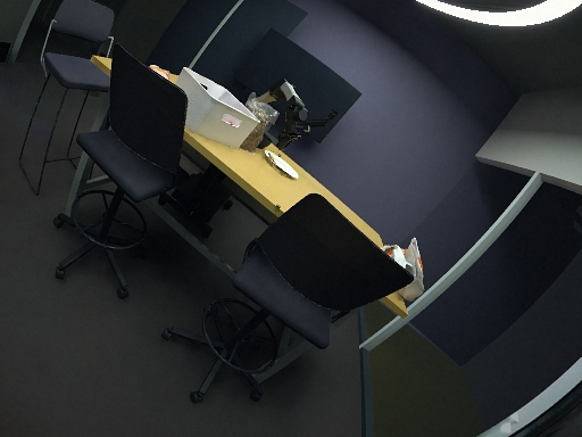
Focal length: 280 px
Which is further into the scene, pixel (197, 104) or the stool at (79, 25)? Tell me briefly. the stool at (79, 25)
Camera distance of the white basket at (201, 113)? Answer in a sentence. The white basket at (201, 113) sits about 0.944 m away.
Distance from camera: which is greater, pixel (274, 90) or pixel (60, 268)? Tell me briefly. Looks like pixel (274, 90).
From this vantage point, how far off is pixel (318, 343)? Tell me briefly. Somewhere near 1.013 m.
How far is pixel (158, 71) from where the picture was taken? Answer in a sentence. It's roughly 1.180 m from the lens.
How far away does the white plate at (279, 163) sit from the point where this was shot? Tell me briefly. Close to 1.523 m.
How far is the white basket at (201, 113) from the stool at (79, 25)? Answer in a sentence. It comes to 1.405 m.
What is the depth value of pixel (192, 80)? Tell me briefly. About 1.004 m from the camera.
